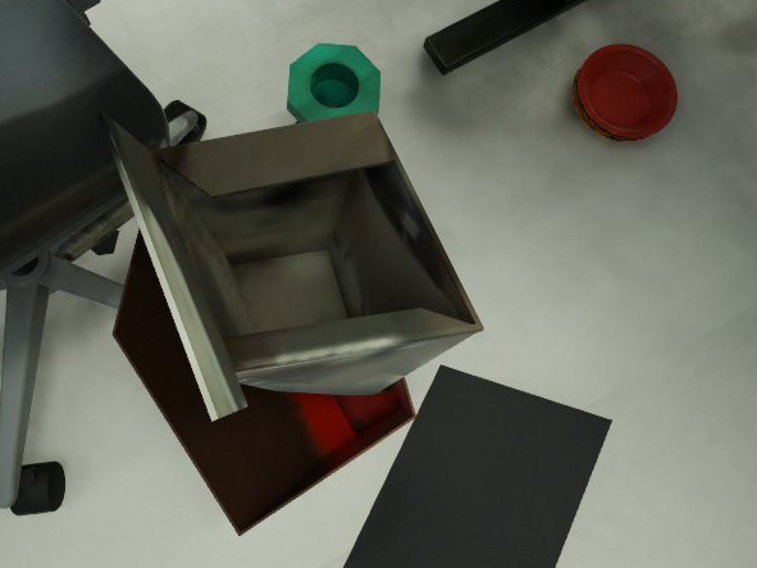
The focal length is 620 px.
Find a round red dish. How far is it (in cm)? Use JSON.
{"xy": [619, 78], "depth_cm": 109.3}
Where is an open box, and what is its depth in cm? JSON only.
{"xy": [311, 233], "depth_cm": 75.7}
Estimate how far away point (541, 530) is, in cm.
93.2
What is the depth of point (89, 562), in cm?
88.4
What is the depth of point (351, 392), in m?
0.795
